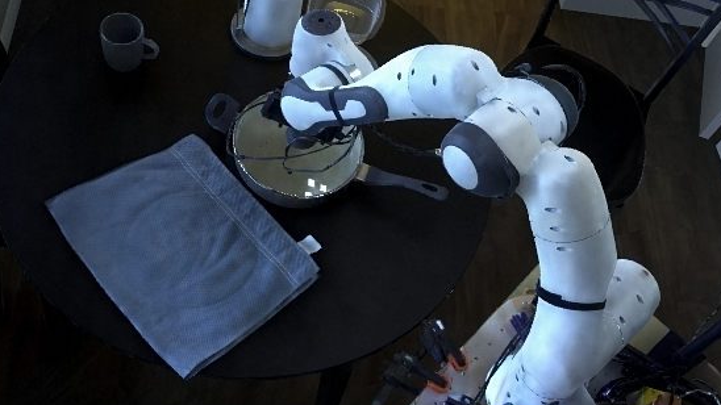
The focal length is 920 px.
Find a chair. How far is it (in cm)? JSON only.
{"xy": [619, 166], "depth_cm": 247.5}
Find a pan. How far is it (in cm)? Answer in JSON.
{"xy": [363, 178], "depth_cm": 189.6}
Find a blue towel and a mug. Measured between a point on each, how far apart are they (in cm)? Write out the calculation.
Blue towel: at (175, 263), depth ≈ 176.9 cm
Mug: at (124, 50), depth ≈ 191.5 cm
Gap in the image plane ≈ 44.5 cm
Depth gap = 191.5 - 176.9 = 14.6 cm
Straight-line distance = √(gap in the image plane² + depth gap²) = √(44.5² + 14.6²) = 46.8 cm
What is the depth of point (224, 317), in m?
1.720
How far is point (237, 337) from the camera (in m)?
1.711
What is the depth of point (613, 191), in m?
2.431
